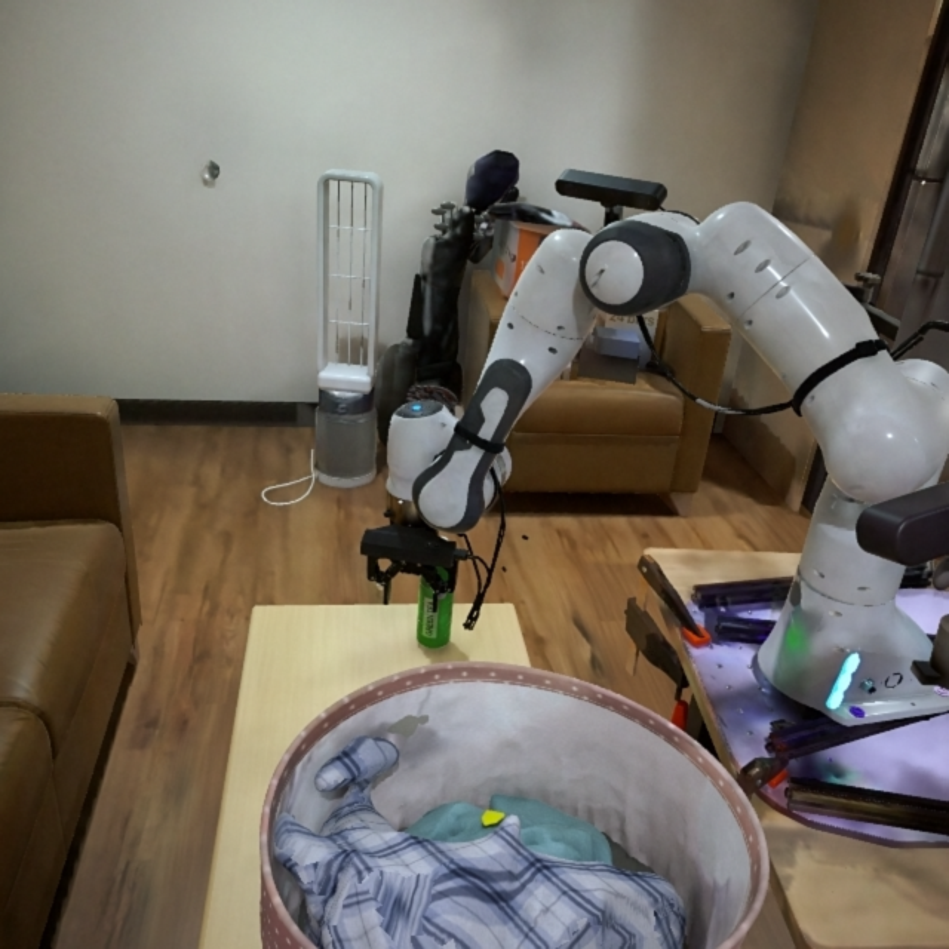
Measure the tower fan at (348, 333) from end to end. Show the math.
Real size ≈ 102.3 cm
Endpoints: (347, 487), (350, 170)
Size in pixels = √((350 - 347)² + (487 - 170)²) = 317 px
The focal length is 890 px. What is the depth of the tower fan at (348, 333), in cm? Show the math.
Distance from the camera = focal length × real size / size in pixels = 890 × 102.3 / 317 = 287.2 cm
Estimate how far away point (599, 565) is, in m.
2.720
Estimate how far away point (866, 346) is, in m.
0.889
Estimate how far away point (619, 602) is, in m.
2.551
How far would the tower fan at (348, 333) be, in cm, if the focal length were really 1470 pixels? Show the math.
Distance from the camera = focal length × real size / size in pixels = 1470 × 102.3 / 317 = 474.4 cm
